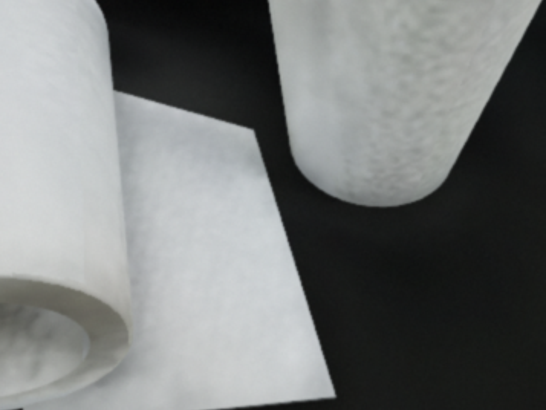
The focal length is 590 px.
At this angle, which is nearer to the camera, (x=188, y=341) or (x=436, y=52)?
(x=436, y=52)

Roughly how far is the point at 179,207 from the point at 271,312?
42 mm

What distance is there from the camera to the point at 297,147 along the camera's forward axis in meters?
0.170

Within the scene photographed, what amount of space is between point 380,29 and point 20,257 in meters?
0.077

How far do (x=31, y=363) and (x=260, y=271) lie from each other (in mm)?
54

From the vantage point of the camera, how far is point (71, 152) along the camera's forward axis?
0.124 m

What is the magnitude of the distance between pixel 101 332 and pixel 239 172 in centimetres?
7.1

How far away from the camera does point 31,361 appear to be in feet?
0.432

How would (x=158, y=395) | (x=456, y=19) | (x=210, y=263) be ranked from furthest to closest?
(x=210, y=263) > (x=158, y=395) > (x=456, y=19)

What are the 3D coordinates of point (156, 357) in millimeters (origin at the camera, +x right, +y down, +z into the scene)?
(-26, 35, 138)

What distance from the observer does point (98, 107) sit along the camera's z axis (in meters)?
0.144

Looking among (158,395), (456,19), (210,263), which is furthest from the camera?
(210,263)

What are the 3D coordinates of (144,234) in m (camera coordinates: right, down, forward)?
(-0.033, 0.008, 0.161)

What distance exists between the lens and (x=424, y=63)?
0.399 feet

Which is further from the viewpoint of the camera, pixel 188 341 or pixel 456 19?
pixel 188 341

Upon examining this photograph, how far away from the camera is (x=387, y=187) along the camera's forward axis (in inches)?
6.31

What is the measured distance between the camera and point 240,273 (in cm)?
15.3

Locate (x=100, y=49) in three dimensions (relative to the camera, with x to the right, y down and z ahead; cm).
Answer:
(-4.4, -4.1, 16.2)

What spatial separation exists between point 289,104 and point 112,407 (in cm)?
8.5

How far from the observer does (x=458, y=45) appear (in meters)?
0.118

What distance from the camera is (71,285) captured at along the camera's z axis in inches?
4.11

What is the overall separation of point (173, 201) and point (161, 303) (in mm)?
33

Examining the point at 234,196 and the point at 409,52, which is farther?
the point at 234,196
